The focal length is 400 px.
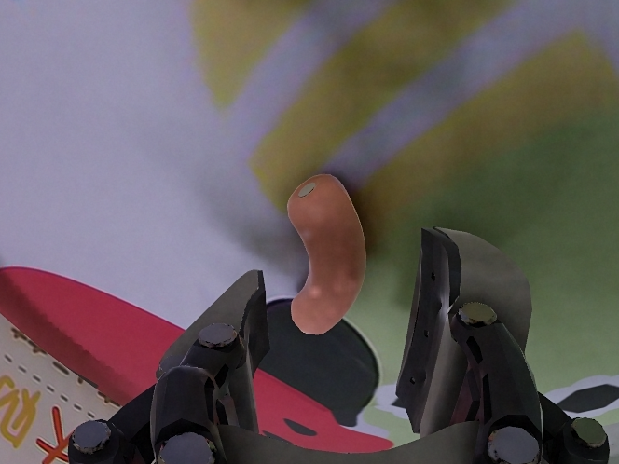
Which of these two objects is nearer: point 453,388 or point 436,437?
point 436,437

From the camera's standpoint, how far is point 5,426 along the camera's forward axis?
0.983 ft

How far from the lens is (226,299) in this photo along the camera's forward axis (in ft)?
0.34

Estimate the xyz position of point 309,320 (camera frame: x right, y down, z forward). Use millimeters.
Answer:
(0, 32, 144)

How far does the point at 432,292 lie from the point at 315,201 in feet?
0.13

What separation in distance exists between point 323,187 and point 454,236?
1.49 inches

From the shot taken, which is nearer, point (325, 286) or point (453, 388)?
point (453, 388)

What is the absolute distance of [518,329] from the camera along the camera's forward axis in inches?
3.10

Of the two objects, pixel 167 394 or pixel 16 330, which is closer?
pixel 167 394

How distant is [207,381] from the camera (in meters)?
0.06

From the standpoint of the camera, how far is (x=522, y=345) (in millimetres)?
80

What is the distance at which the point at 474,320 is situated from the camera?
0.230 feet

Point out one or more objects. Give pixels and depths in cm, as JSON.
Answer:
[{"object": "pink curved stick", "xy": [309, 210], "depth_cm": 10.9}]

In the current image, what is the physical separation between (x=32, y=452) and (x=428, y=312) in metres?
0.45

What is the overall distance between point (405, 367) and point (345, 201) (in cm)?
5.4

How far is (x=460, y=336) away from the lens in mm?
71

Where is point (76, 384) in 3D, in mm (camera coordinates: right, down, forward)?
(-272, 175, 389)

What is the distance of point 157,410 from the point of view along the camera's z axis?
0.05 metres
